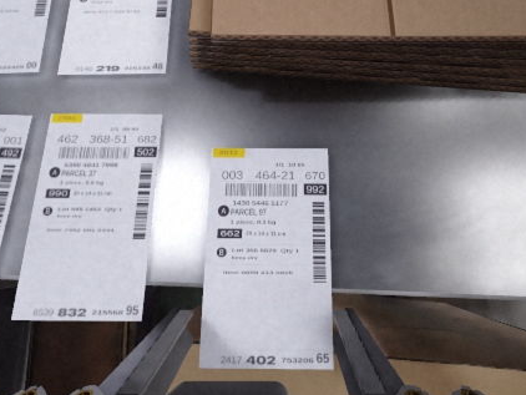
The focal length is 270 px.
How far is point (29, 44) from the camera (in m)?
0.200
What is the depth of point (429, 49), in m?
0.161
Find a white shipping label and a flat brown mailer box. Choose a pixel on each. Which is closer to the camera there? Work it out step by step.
White shipping label: pixel (112, 0), depth ≈ 20.8 cm
Flat brown mailer box: pixel (453, 59), depth ≈ 16.7 cm
Depths: 16.7 < 20.8
Closer to the camera: flat brown mailer box
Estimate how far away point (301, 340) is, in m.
0.159
